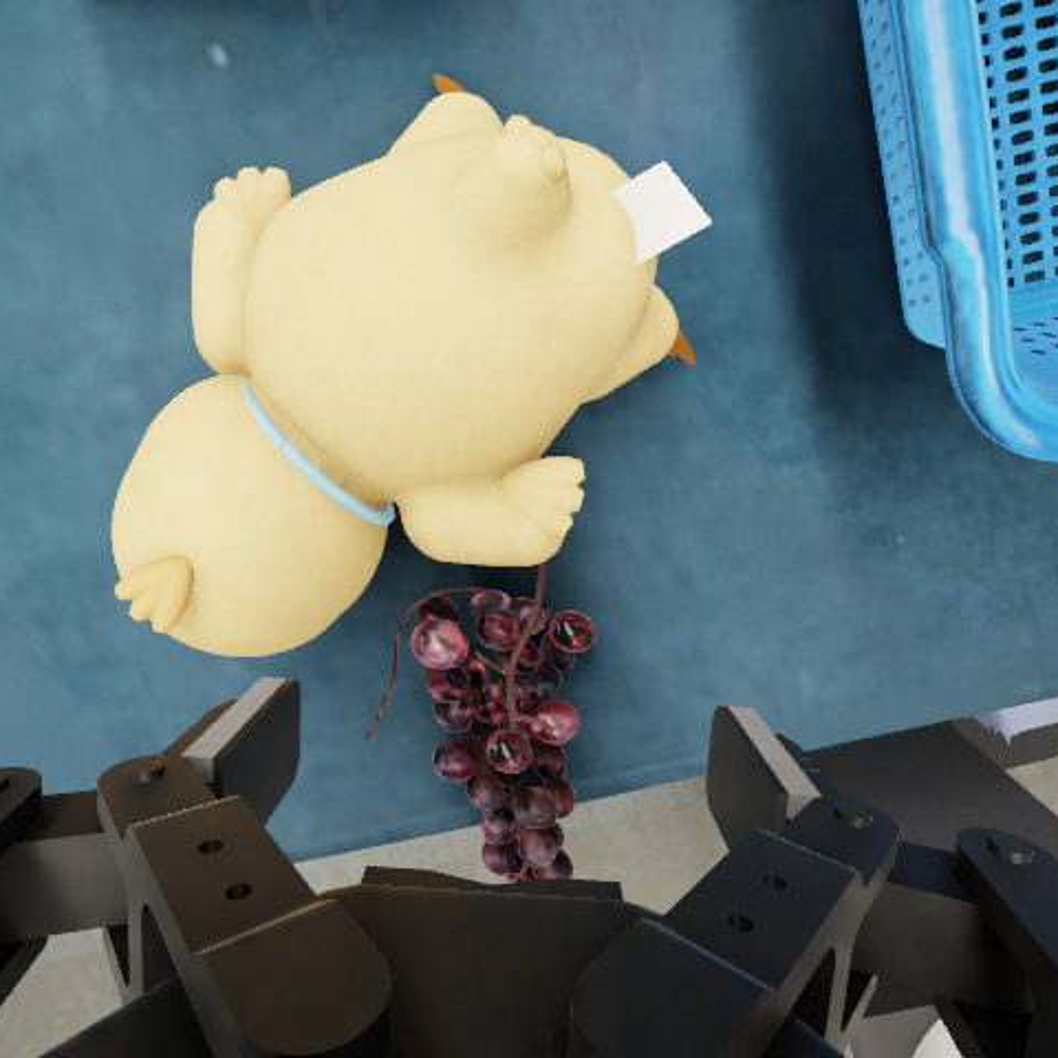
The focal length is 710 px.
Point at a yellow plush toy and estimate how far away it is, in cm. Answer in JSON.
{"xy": [322, 349], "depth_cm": 20.5}
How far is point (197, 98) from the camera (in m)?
0.285
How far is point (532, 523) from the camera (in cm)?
23.5
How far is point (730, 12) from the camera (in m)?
0.270
